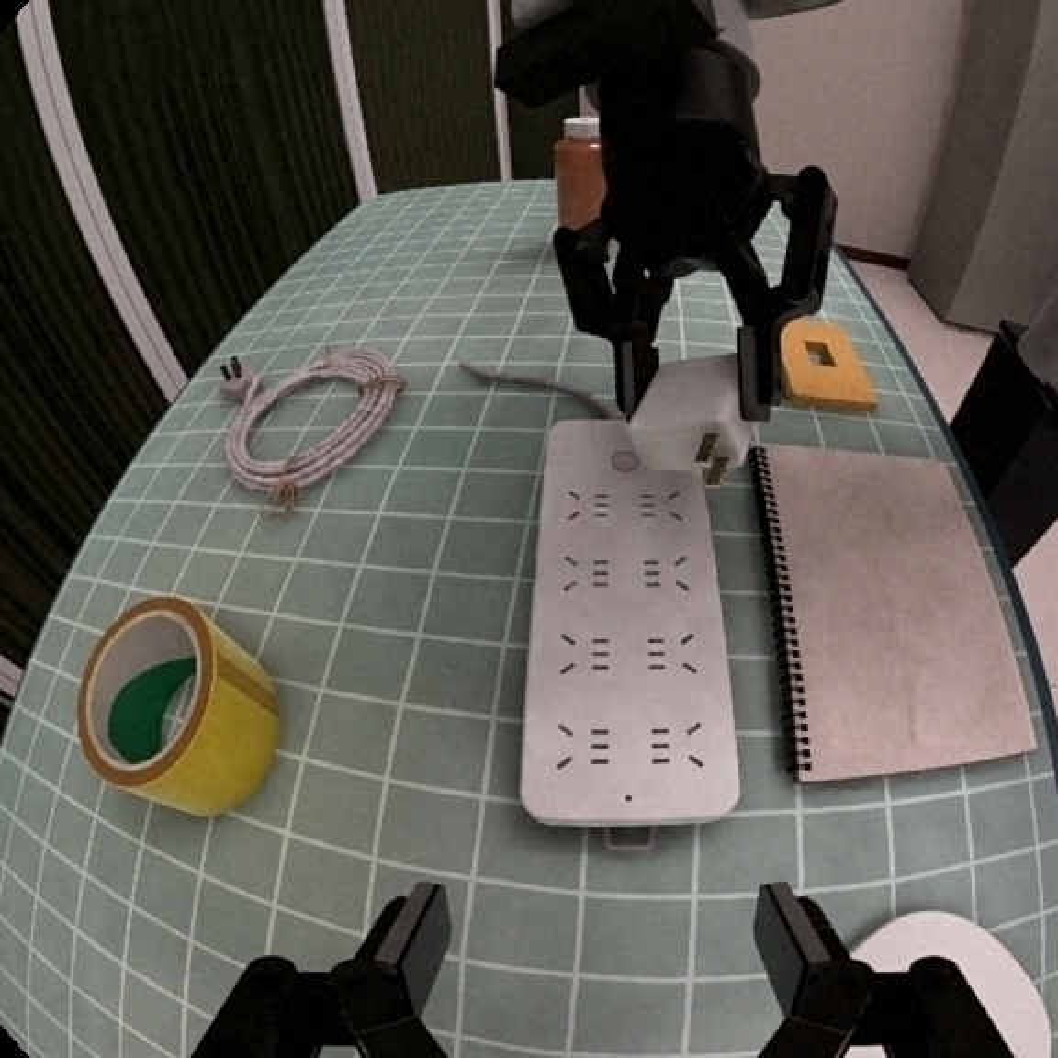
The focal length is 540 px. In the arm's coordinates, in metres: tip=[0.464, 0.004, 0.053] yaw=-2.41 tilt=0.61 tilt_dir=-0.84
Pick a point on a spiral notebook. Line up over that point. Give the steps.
Spiral notebook: pixel (886, 649)
Going straight down, the gripper lands at: (602, 895)
Error right in the image ~ 0.147 m
Error up in the image ~ 0.108 m
Image right, in the arm's axes = (cos(yaw), sin(yaw)) = (cos(-2.41), sin(-2.41)) = (-0.744, -0.668)
Image up, in the arm's axes = (-sin(yaw), cos(yaw)) = (0.668, -0.744)
Move = error right * image right + error up * image up = 0.147 * (-0.744, -0.668) + 0.108 * (0.668, -0.744) = (-0.037, -0.179) m
Target = tip + move = (0.464, 0.004) + (-0.037, -0.179) = (0.427, -0.175) m
Distance to move = sqrt((-0.037)**2 + (-0.179)**2) = 0.183 m
Lined up already (within 0.02 m)? 0.183 >= 0.02, so no
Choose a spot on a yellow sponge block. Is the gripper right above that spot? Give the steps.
Yellow sponge block: pixel (821, 392)
Going straight down, the gripper lands at: (602, 895)
Error right in the image ~ 0.164 m
Error up in the image ~ 0.314 m
Image right, in the arm's axes = (cos(yaw), sin(yaw)) = (cos(-2.41), sin(-2.41)) = (-0.744, -0.668)
Image up, in the arm's axes = (-sin(yaw), cos(yaw)) = (0.668, -0.744)
Move = error right * image right + error up * image up = 0.164 * (-0.744, -0.668) + 0.314 * (0.668, -0.744) = (0.088, -0.343) m
Target = tip + move = (0.464, 0.004) + (0.088, -0.343) = (0.552, -0.339) m
Distance to move = sqrt(0.088**2 + (-0.343)**2) = 0.354 m
Lined up (within 0.02 m)? 0.354 >= 0.02, so no
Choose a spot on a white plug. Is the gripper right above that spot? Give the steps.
White plug: pixel (678, 403)
Going straight down, the gripper lands at: (602, 895)
Error right in the image ~ 0.031 m
Error up in the image ~ 0.177 m
Image right, in the arm's axes = (cos(yaw), sin(yaw)) = (cos(-2.41), sin(-2.41)) = (-0.744, -0.668)
Image up, in the arm's axes = (-sin(yaw), cos(yaw)) = (0.668, -0.744)
Move = error right * image right + error up * image up = 0.031 * (-0.744, -0.668) + 0.177 * (0.668, -0.744) = (0.095, -0.152) m
Target = tip + move = (0.464, 0.004) + (0.095, -0.152) = (0.559, -0.148) m
Distance to move = sqrt(0.095**2 + (-0.152)**2) = 0.179 m
Lined up (within 0.02 m)? 0.179 >= 0.02, so no
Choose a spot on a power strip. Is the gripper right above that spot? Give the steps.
Power strip: pixel (654, 682)
Going straight down, the gripper lands at: (602, 895)
Error right in the image ~ 0.023 m
Error up in the image ~ 0.091 m
Image right, in the arm's axes = (cos(yaw), sin(yaw)) = (cos(-2.41), sin(-2.41)) = (-0.744, -0.668)
Image up, in the arm's axes = (-sin(yaw), cos(yaw)) = (0.668, -0.744)
Move = error right * image right + error up * image up = 0.023 * (-0.744, -0.668) + 0.091 * (0.668, -0.744) = (0.044, -0.083) m
Target = tip + move = (0.464, 0.004) + (0.044, -0.083) = (0.508, -0.079) m
Distance to move = sqrt(0.044**2 + (-0.083)**2) = 0.094 m
Lined up (within 0.02 m)? 0.094 >= 0.02, so no
